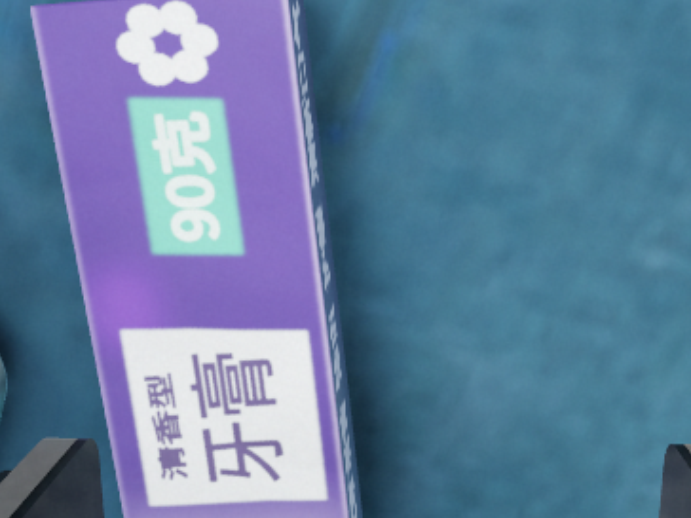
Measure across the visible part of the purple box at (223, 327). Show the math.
Actual span ~ 6.2 cm
Opposite edges: (91, 343), (339, 314)
Span in the image = sqrt((339 - 91)**2 + (343 - 314)**2) = 250 px
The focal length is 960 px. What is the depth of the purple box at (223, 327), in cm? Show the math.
Distance = focal length * actual span / span in the image = 960 * 6.2 / 250 = 23.8 cm
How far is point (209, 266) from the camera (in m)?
0.232
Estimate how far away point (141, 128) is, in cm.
22.3
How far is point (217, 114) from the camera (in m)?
0.223
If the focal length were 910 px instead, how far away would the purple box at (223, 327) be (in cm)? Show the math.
Distance = focal length * actual span / span in the image = 910 * 6.2 / 250 = 22.6 cm
